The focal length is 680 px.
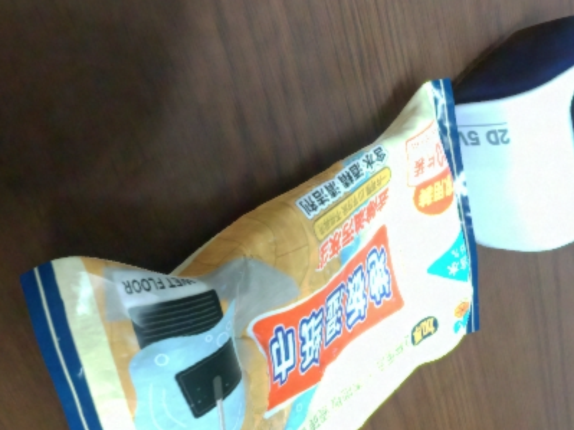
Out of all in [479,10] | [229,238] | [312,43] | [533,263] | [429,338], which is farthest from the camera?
[533,263]

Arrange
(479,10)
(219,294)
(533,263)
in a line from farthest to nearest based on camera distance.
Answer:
(533,263)
(479,10)
(219,294)

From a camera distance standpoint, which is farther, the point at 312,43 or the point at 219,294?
the point at 312,43

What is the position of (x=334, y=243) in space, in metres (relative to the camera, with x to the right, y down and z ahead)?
(0.017, 0.010, 0.244)

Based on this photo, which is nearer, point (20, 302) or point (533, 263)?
point (20, 302)

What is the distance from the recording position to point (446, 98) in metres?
0.306

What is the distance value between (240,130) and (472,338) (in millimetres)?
216

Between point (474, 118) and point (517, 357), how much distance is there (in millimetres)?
193

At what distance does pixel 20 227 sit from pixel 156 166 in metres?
0.053

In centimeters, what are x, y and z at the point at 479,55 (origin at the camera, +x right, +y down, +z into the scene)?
(10.5, -8.6, 37.9)

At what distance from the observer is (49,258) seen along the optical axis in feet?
0.711

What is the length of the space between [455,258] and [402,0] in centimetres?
12.4

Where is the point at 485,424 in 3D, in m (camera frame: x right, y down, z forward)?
(0.126, 0.134, 0.426)

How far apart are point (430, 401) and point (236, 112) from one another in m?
0.210

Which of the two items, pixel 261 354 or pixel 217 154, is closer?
pixel 261 354

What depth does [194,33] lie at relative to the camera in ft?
0.817

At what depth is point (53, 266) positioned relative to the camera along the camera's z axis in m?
0.185

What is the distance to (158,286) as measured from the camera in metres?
0.193

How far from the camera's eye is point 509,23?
398mm

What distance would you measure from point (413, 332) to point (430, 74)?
0.132 metres

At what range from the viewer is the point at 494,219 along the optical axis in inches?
14.11

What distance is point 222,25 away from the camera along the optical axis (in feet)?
0.843

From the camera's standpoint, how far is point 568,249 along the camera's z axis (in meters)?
0.484
